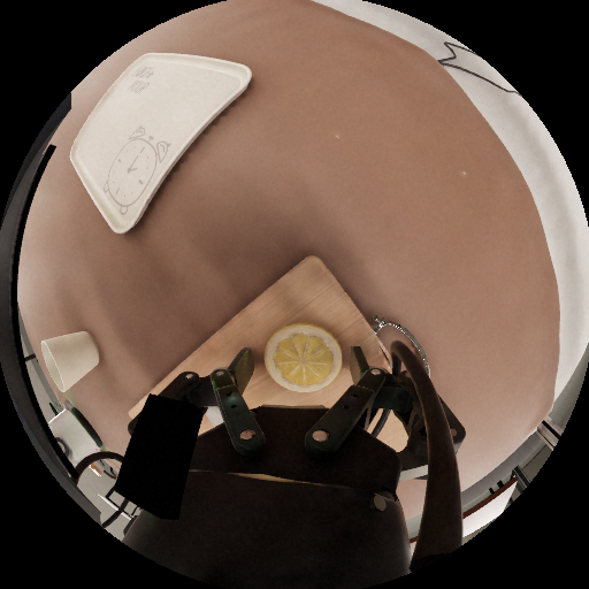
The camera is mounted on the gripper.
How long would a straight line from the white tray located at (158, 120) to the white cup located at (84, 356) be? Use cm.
31.5 centimeters
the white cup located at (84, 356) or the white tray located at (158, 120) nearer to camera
the white tray
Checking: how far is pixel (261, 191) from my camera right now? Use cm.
15.2 centimeters
